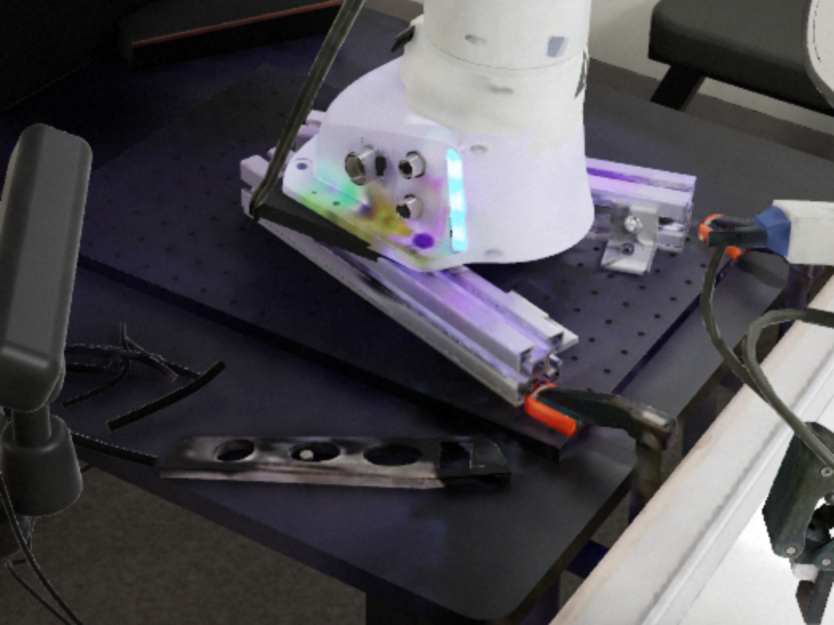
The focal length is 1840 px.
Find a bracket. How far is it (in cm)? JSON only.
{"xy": [488, 459], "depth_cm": 116.8}
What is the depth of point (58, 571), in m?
2.082
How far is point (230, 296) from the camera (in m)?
1.283
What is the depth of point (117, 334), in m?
1.258
